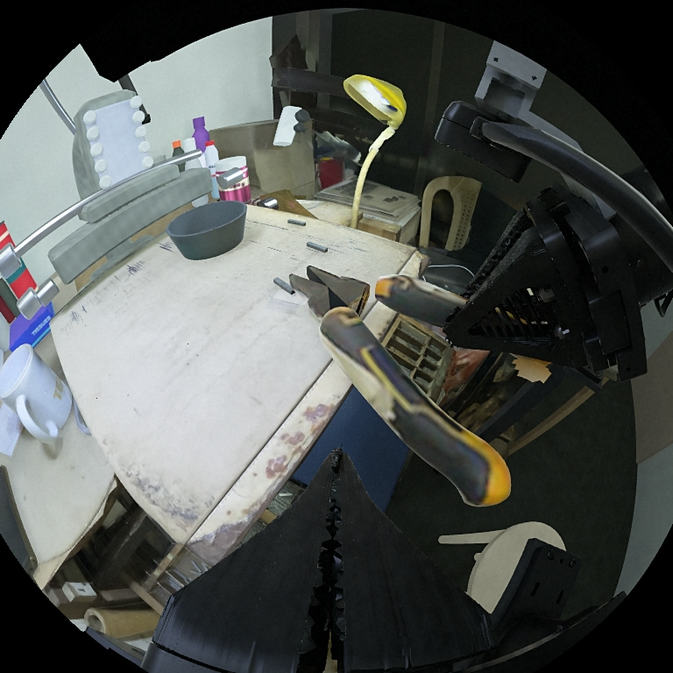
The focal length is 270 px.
1. Relative to the gripper's current aim, how far over and up or down is the point at [54, 440] in centimetres?
left by 33.2, then down by 9.6
2. Along the approach axis, how far is the dark grey bowl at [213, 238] ahead of the jaws in centimetres? Number only.
16.3
3. The white mug near [51, 404] is to the right of the end effector, true? Yes or no?
No.
4. Okay so which is closer to the fingers, the yellow desk lamp near [386, 98] or the point at [574, 292]?
point at [574, 292]
5. How much do the fingers need to go left or right to get in line with the dark grey bowl in centimetres?
left by 12.3
6. If you want to line up with the point at [97, 470], is it a left or a right move?
left
7. How much farther forward along the approach axis is the white mug near [51, 404] than the fingertips in centimetres? Number only.
6.2
